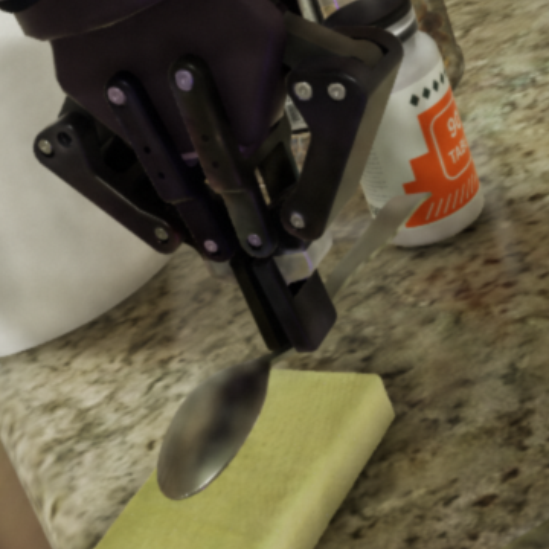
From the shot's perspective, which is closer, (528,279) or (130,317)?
(528,279)

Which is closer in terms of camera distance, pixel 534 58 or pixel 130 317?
pixel 130 317

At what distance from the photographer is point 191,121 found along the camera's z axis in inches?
13.21

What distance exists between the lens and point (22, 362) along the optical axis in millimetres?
585

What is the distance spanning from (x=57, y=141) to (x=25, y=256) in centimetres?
20.8

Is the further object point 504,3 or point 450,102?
point 504,3

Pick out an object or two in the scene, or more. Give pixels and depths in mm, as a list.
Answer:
- metal spoon (209, 438): 337 mm

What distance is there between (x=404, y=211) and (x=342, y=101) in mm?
131

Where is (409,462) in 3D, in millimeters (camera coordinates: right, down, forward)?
(48, 67, 417)

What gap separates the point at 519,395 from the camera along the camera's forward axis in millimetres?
428

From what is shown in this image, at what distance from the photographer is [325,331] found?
0.385 meters

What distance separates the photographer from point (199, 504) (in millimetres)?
404

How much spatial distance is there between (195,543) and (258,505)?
2.5cm

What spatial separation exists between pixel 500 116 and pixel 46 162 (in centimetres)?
31.0

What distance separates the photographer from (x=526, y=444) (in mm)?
405

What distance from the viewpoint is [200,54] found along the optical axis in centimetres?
32.8

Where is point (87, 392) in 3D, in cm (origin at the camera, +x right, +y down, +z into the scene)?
(-8.7, 5.5, 53.6)

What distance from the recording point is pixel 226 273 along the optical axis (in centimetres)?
38.0
